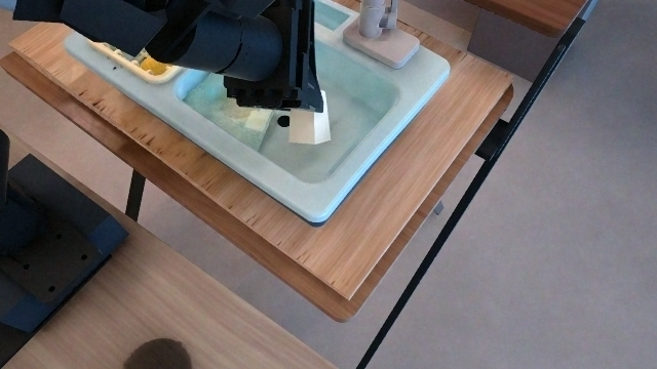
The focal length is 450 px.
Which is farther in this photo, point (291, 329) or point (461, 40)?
point (461, 40)

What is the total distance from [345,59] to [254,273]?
808 millimetres

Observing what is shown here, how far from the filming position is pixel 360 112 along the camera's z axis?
0.565 meters

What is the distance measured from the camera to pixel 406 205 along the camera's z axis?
53.0 centimetres

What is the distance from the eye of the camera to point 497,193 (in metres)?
1.337

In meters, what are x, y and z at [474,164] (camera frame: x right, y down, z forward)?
(0.449, -0.062, 1.387)

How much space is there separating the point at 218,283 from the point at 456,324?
2.675 ft

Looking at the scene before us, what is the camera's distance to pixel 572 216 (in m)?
1.297

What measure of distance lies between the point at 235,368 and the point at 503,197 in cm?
106.8

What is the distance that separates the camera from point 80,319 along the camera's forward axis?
1.616ft

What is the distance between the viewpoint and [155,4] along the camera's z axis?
292 mm

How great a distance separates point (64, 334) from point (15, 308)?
61mm

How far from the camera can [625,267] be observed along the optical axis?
122.2 centimetres

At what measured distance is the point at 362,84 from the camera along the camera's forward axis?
551 mm

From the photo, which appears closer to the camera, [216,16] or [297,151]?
[216,16]

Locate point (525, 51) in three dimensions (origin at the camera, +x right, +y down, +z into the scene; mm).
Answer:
(645, -436, 1482)
